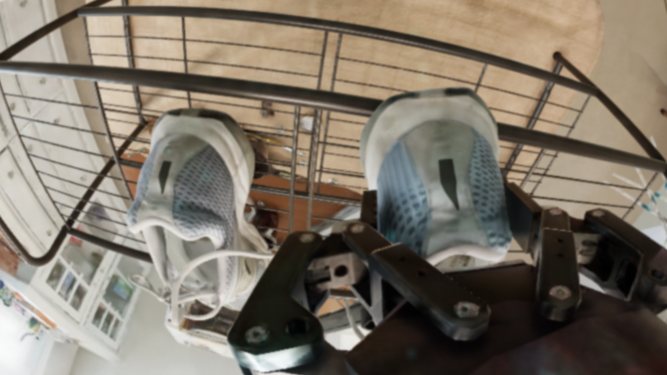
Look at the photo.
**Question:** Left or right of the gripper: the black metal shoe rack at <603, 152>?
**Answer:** right

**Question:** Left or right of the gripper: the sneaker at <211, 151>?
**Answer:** left

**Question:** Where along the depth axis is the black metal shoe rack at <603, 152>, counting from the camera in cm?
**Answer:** approximately 25.0 centimeters

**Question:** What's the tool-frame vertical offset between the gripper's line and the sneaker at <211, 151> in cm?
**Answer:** up: 1.8 centimeters

